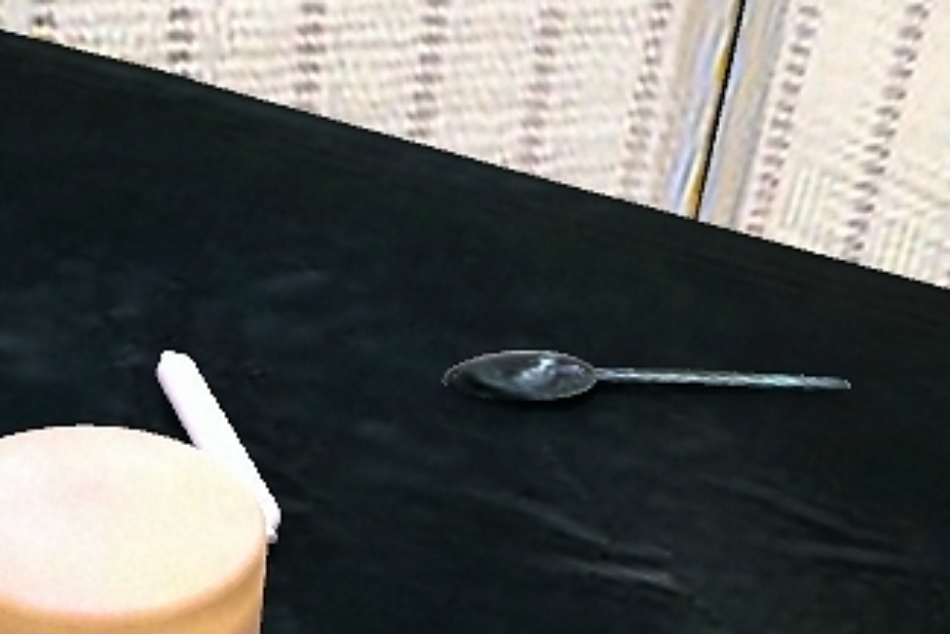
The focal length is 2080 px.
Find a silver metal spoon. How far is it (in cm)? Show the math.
Pixel: (565, 381)
Edge pixels: (444, 375), (782, 375)
Size in pixels = 782 - 444 = 338 px
True size ~ 10.6 cm
Depth = focal length * true size / size in pixels = 2080 * 10.6 / 338 = 65.2 cm
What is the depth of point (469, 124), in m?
1.073
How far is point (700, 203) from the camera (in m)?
1.162
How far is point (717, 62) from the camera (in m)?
1.116
